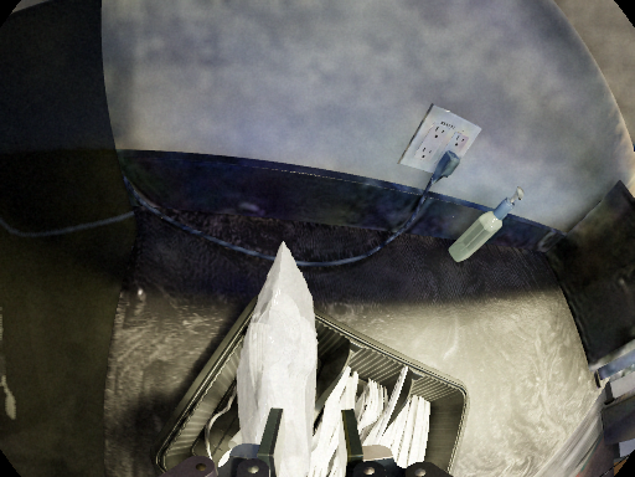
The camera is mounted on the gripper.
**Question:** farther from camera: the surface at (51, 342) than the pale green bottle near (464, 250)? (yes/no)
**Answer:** No

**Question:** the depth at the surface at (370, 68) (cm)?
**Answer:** I'd estimate 27.0 cm.

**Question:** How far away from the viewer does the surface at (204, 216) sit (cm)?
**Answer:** Somewhere near 40.5 cm.

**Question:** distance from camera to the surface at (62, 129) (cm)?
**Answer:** That's 12.2 cm.

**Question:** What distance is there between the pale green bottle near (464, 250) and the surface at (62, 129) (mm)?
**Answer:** Somewhere around 634 mm.

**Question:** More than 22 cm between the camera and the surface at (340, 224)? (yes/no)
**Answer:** Yes

